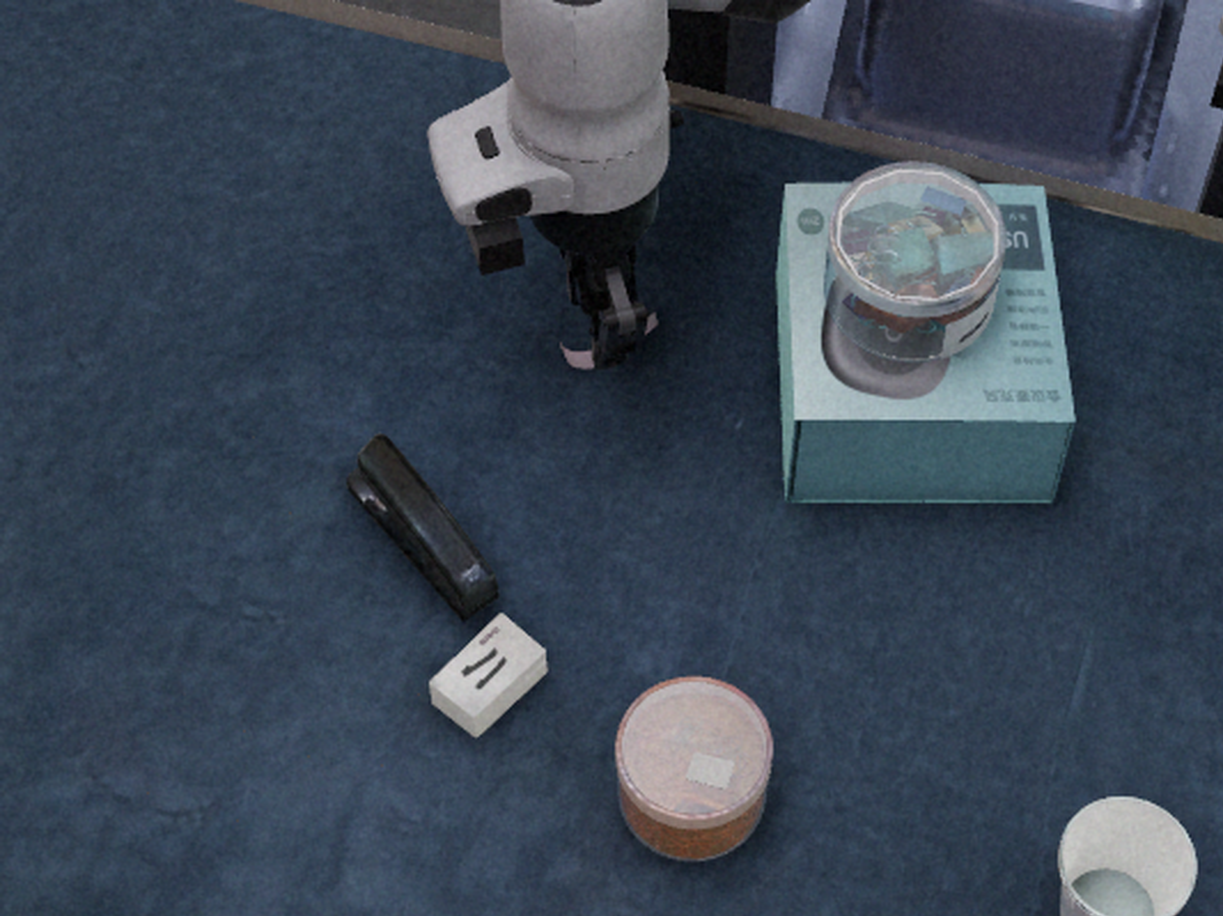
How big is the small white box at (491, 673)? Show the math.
True size ≈ 6.5 cm
Endpoints: (449, 716), (529, 636)
Apparent size = √((529 − 449)² + (716 − 636)²) = 113 px
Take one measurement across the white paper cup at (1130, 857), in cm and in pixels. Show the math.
True size ≈ 7.3 cm
Endpoints: (1058, 857), (1195, 857)
Apparent size = 1195 − 1058 = 137 px
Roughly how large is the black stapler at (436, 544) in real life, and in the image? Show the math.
True size ≈ 11.9 cm
Endpoints: (358, 452), (488, 604)
Apparent size = √((488 − 358)² + (604 − 452)²) = 200 px
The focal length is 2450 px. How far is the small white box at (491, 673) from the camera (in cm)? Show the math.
Depth = focal length × true size / apparent size = 2450 × 6.5 / 113 = 140.9 cm
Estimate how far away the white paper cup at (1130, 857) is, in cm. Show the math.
Depth = focal length × true size / apparent size = 2450 × 7.3 / 137 = 130.5 cm
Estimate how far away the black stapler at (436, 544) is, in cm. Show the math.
Depth = focal length × true size / apparent size = 2450 × 11.9 / 200 = 145.8 cm
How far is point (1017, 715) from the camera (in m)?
1.44
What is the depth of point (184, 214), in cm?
161.2
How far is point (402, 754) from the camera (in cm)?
141.4
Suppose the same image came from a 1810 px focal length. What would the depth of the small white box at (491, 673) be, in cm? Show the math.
Depth = focal length × true size / apparent size = 1810 × 6.5 / 113 = 104.1 cm
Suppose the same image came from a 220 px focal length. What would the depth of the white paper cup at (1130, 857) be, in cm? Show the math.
Depth = focal length × true size / apparent size = 220 × 7.3 / 137 = 11.7 cm
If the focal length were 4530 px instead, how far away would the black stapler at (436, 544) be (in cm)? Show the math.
Depth = focal length × true size / apparent size = 4530 × 11.9 / 200 = 269.5 cm
